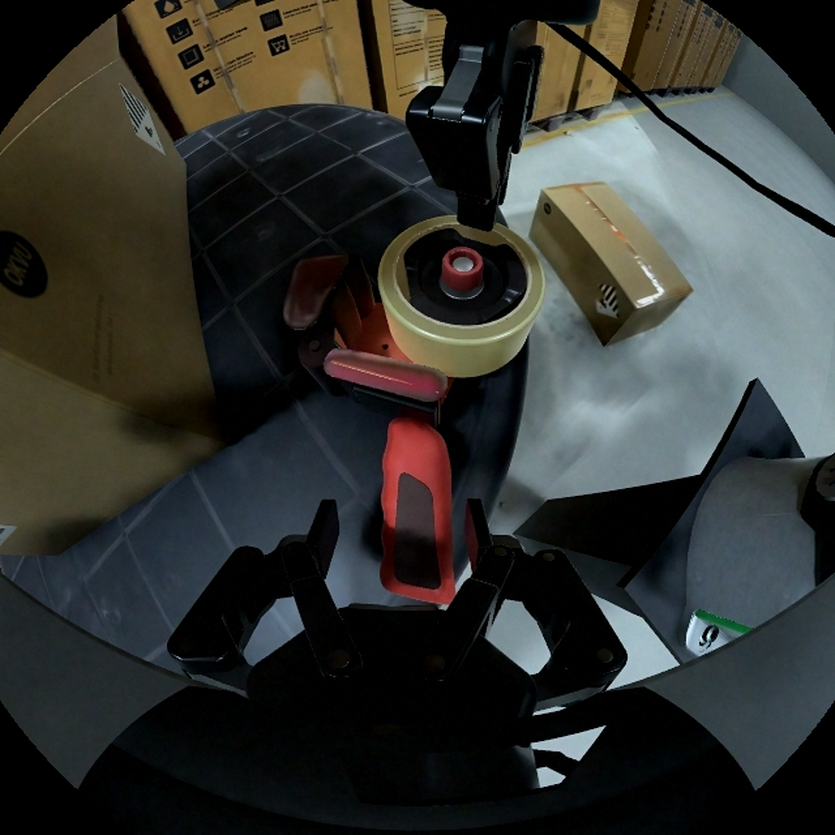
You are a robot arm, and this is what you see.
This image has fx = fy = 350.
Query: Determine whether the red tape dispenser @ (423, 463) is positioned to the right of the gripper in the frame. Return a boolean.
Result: true
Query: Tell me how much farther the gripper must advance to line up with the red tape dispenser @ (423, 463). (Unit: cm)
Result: About 0.6cm, forward only.
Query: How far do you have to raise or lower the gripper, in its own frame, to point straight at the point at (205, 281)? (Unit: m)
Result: The gripper should go 0.137m up.
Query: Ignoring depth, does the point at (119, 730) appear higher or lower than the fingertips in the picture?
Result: The point at (119, 730) is lower in the picture.
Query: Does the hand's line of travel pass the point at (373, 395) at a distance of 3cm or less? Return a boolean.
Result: false
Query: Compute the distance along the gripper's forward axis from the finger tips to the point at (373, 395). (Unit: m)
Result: Approximately 0.021m.
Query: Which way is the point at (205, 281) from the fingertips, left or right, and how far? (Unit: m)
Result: That's 0.198m to the left.
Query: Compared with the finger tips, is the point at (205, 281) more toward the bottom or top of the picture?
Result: The point at (205, 281) is closer to the top edge than the finger tips.
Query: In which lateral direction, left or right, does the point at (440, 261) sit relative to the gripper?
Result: For the point at (440, 261), it's right.
